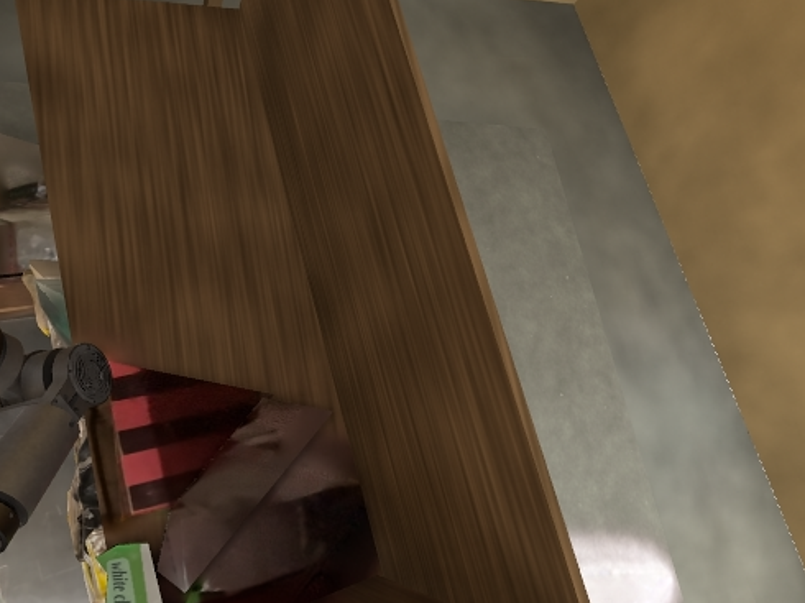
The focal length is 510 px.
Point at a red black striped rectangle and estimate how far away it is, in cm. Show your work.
Location: (163, 447)
Edges: (164, 509), (190, 377)
Size in pixels = sqrt((190 - 164)^2 + (509 - 377)^2) = 135 px
Actual size: about 19.3 cm
Depth = focal length * actual size / size in pixels = 510 * 19.3 / 135 = 72.9 cm
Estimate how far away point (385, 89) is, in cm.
59.3
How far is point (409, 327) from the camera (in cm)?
63.0
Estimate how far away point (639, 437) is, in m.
1.874
